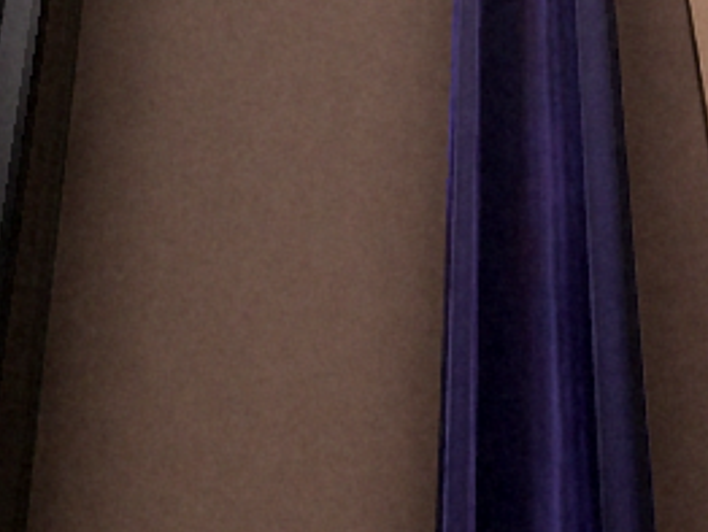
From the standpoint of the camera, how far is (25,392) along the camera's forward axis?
0.696ft

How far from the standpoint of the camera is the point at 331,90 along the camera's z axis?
0.26m

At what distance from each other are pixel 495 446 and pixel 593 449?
19 mm

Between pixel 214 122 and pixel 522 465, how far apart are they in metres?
0.11

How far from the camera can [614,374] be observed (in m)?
0.18

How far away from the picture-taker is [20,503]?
0.20 metres

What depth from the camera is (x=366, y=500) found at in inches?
7.92

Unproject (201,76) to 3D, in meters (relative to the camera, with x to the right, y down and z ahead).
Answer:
(-0.036, -0.045, 0.269)

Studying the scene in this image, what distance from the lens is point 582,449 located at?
20.0cm

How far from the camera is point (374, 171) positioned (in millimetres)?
247

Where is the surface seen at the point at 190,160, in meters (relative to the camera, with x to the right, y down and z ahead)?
(-0.037, -0.024, 0.254)

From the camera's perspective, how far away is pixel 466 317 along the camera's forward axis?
0.655 feet

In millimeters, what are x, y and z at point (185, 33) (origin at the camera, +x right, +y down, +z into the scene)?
(-41, -57, 278)

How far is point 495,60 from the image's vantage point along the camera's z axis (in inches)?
10.26
